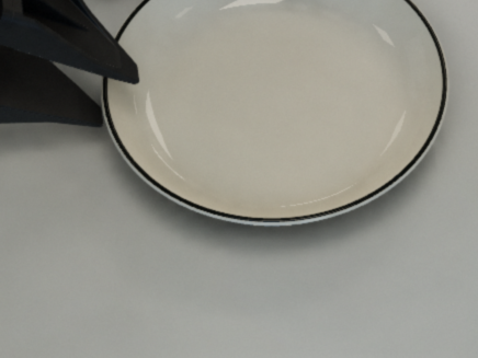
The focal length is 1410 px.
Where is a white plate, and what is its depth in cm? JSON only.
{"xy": [228, 136], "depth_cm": 75.4}
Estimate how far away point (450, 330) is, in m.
0.70
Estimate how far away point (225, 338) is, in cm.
69.7
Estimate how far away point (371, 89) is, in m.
0.77
